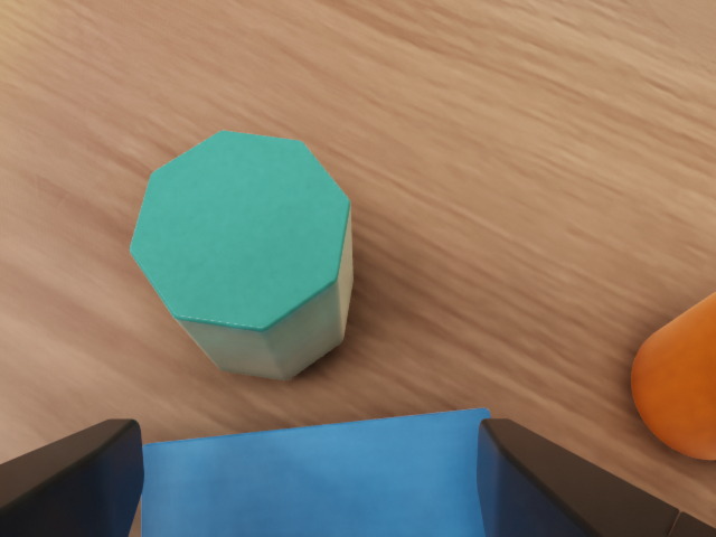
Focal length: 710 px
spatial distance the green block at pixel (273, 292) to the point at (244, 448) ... 27 millimeters.
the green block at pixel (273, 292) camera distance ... 114 millimeters.
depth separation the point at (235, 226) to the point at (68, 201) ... 48 millimeters.
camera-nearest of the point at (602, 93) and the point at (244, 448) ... The point at (244, 448).
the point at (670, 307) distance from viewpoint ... 156 millimeters.
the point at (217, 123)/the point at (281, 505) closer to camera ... The point at (281, 505).
